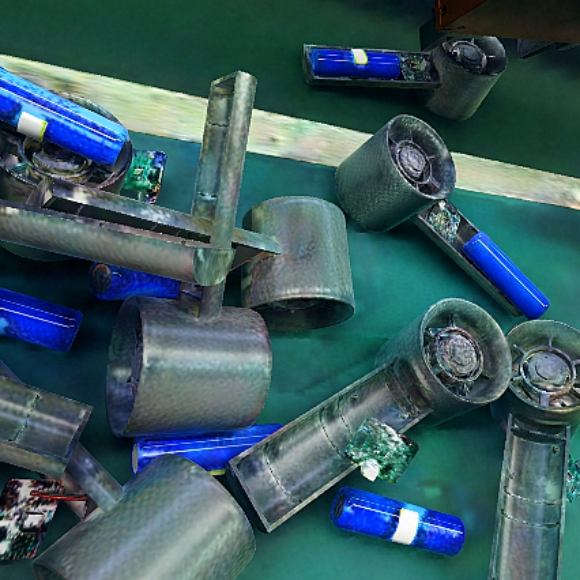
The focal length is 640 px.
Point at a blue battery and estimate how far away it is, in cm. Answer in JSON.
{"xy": [380, 512], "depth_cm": 28.2}
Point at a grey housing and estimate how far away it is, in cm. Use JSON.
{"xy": [277, 479], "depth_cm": 26.6}
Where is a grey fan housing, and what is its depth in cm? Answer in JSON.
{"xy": [407, 155], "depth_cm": 36.4}
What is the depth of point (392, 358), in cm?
31.1
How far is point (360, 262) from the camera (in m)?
0.37
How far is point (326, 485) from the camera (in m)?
0.27
